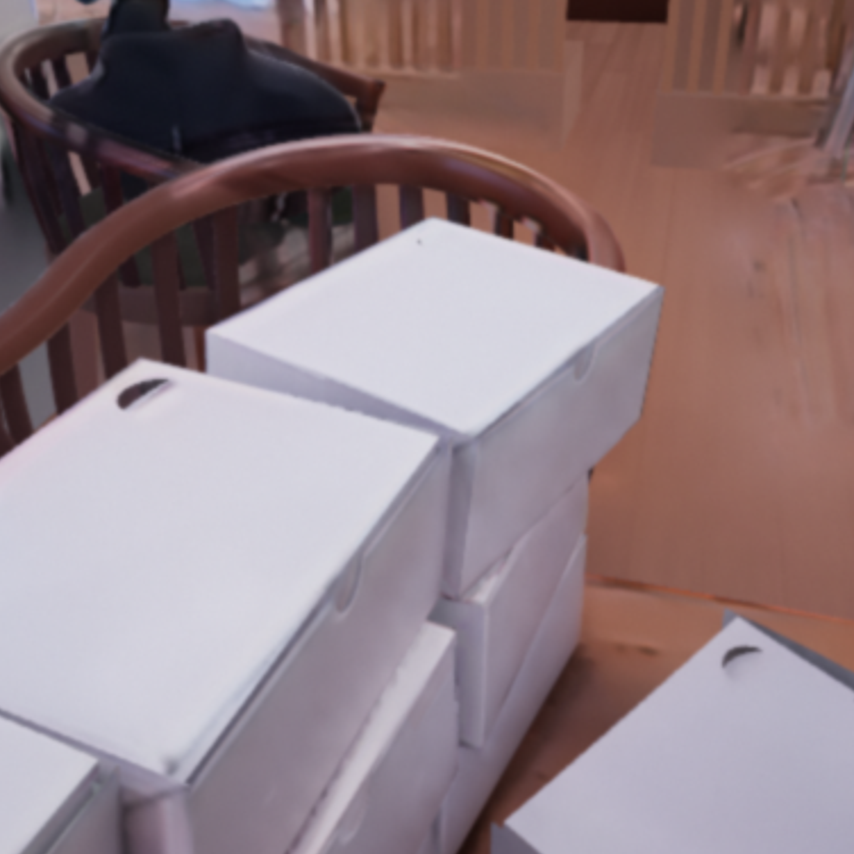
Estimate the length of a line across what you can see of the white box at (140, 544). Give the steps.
True size ≈ 13.7 cm
Opposite edges: (22, 442), (358, 731)
Size in pixels = √((358 − 22)² + (731 − 442)²) = 443 px
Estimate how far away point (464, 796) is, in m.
0.47
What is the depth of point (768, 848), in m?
0.40
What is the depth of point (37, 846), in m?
0.23
